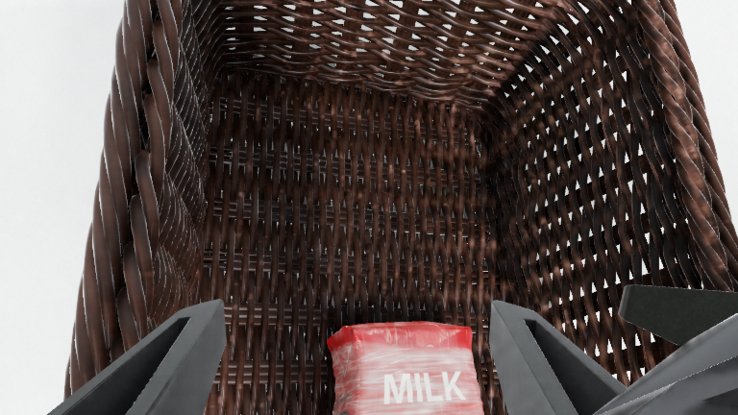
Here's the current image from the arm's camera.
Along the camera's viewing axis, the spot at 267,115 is 27.4 cm out.
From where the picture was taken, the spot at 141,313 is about 14.0 cm away.
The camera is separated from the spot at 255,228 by 25.3 cm.
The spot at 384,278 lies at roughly 26.2 cm from the camera.
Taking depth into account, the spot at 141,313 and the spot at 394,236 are 14.6 cm apart.
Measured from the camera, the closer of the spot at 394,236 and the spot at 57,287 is the spot at 57,287.
